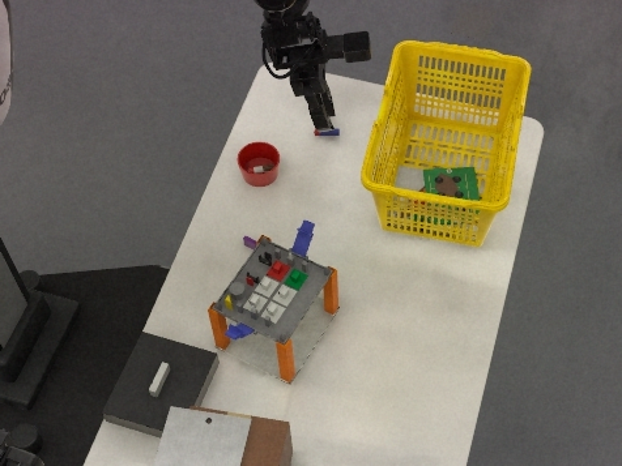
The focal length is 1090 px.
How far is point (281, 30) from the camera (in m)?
1.869
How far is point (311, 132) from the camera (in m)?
2.137
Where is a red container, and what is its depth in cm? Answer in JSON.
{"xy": [246, 159], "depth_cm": 207.5}
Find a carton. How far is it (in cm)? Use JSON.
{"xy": [268, 439], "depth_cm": 165.3}
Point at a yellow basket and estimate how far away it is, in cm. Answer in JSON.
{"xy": [407, 86], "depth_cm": 210.1}
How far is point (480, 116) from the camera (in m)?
2.128
